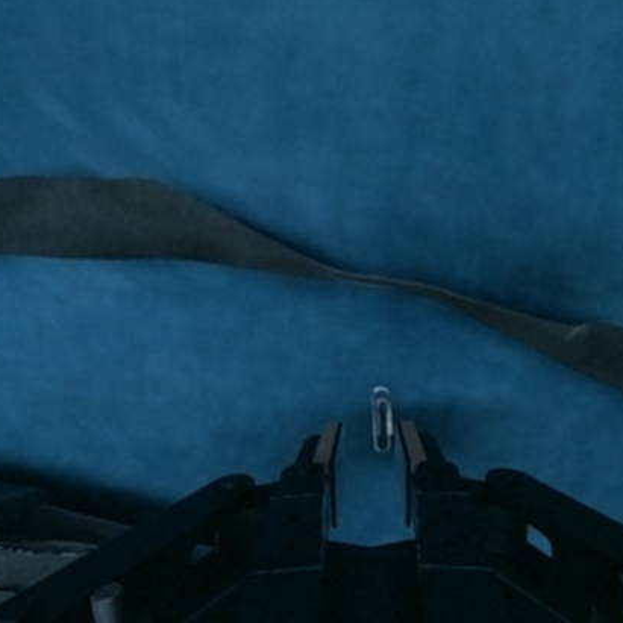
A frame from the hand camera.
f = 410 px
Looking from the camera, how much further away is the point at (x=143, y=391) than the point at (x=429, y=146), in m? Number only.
0.026

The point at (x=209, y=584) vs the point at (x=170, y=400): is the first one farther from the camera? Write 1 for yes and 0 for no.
0

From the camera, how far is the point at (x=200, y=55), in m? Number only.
0.168

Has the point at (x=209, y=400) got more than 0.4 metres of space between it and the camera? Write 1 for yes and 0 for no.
0

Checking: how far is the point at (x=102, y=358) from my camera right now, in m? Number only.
0.185

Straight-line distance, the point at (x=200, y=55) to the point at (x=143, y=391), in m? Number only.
0.131

